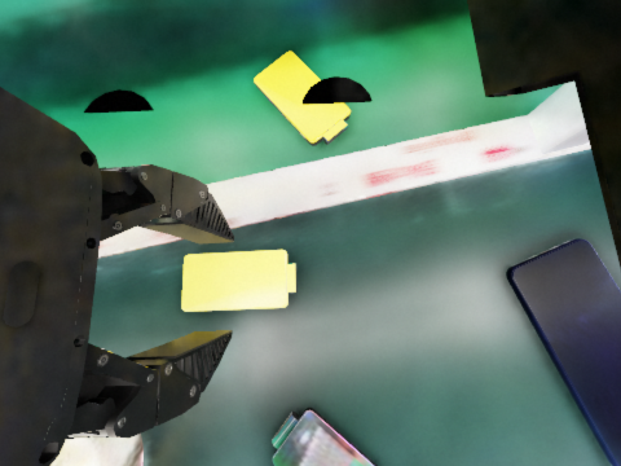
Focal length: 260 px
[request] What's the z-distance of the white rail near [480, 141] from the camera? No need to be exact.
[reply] Looks like 23 cm.
